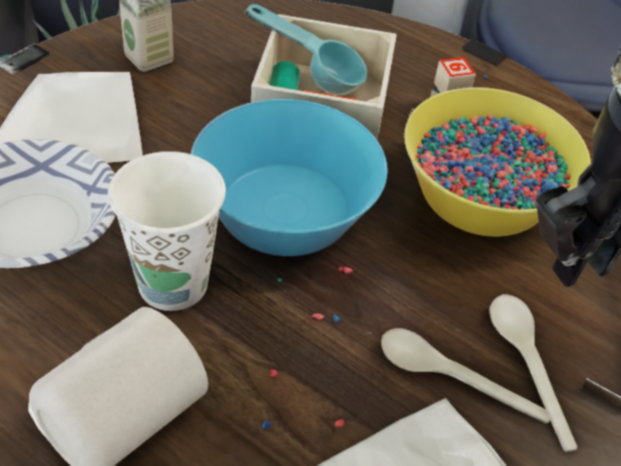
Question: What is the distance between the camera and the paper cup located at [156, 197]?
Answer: 0.717 m

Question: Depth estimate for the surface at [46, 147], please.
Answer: 0.802 m

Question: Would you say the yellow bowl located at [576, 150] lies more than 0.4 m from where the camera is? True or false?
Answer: True

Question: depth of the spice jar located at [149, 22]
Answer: 0.905 m

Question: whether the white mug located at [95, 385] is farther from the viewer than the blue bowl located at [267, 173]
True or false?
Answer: False

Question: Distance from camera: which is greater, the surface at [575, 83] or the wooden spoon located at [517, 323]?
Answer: The surface at [575, 83]

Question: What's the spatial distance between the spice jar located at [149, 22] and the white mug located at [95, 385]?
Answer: 0.459 m

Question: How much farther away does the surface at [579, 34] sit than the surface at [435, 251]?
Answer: 1.351 m

